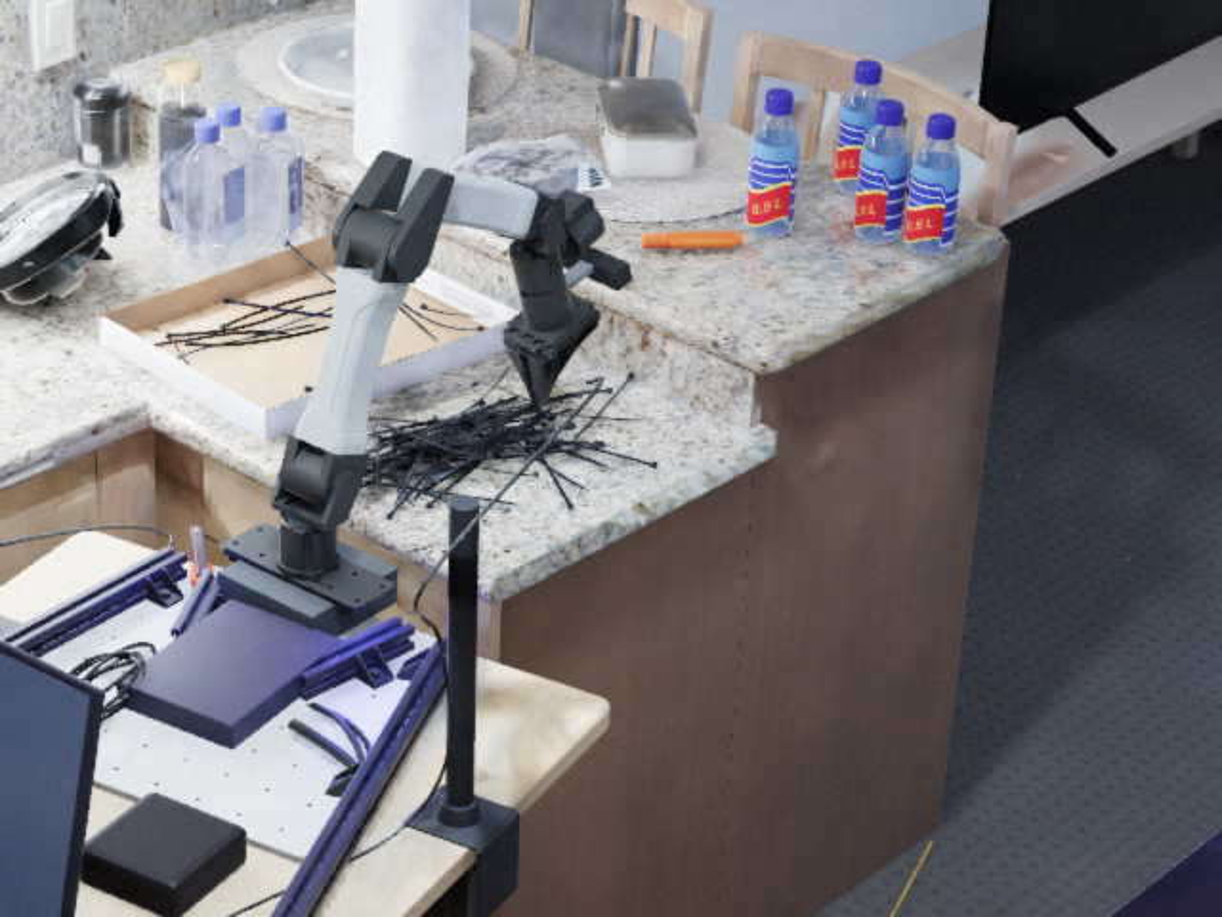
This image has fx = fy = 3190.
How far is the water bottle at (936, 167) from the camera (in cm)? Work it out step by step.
Real size ≈ 18.2 cm
Edges: (926, 255), (943, 112)
Apparent size = √((943 − 926)² + (255 − 112)²) = 144 px
Depth = focal length × real size / apparent size = 3190 × 18.2 / 144 = 403.2 cm
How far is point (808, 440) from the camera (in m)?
3.952
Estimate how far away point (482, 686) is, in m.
3.412
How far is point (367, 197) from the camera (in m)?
3.401
